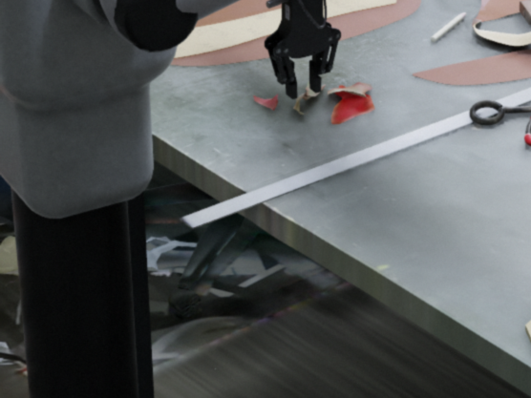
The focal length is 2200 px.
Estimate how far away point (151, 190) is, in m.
4.14
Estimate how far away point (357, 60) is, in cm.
277.6
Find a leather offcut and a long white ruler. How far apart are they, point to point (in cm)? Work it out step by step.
Leather offcut: pixel (341, 114), depth ≈ 263.8 cm
Long white ruler: pixel (318, 176), depth ≈ 250.6 cm
Gap across the image ≈ 7.9 cm
Depth gap = 263.8 - 250.6 = 13.2 cm
Straight-line distance = √(gap across the image² + depth gap²) = √(7.9² + 13.2²) = 15.4 cm
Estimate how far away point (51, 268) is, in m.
2.47
